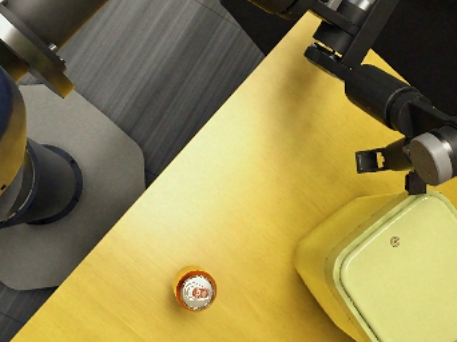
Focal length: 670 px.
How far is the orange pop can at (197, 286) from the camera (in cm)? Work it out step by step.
True size ~ 6.3 cm
Endpoints: (176, 297), (213, 278)
Size in the image = sqrt((213 - 176)**2 + (297 - 278)**2) = 42 px
Distance from the camera = focal length * true size / size in the image = 670 * 6.3 / 42 = 100.5 cm
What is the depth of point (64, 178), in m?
1.513
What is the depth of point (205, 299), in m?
1.058
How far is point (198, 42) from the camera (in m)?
1.979
